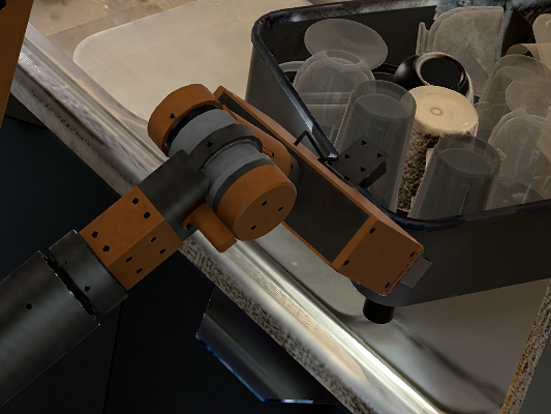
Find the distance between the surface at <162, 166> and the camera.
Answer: 105.3 centimetres
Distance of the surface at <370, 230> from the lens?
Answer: 116.3 centimetres
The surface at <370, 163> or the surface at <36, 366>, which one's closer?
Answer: the surface at <36, 366>
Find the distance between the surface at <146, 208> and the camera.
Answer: 104.4 centimetres
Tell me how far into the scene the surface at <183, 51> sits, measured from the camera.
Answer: 177.9 centimetres
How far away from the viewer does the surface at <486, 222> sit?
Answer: 136.1 centimetres
